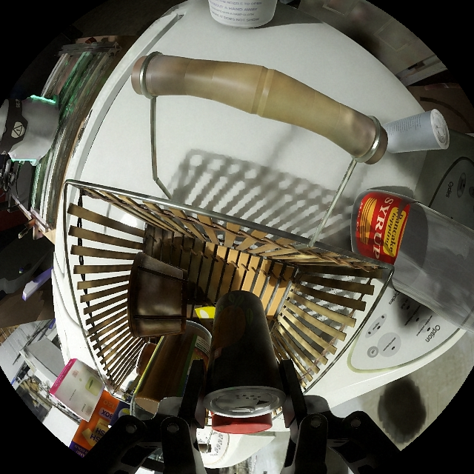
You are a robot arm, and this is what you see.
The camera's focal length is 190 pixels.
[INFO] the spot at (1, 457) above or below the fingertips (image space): below
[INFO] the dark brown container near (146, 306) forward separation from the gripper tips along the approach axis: 4.7 centimeters
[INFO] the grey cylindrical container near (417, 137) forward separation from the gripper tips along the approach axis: 6.2 centimeters
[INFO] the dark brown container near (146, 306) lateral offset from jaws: left: 7.9 centimeters
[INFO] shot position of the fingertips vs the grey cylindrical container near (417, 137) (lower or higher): lower
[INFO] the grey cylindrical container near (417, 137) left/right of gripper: right
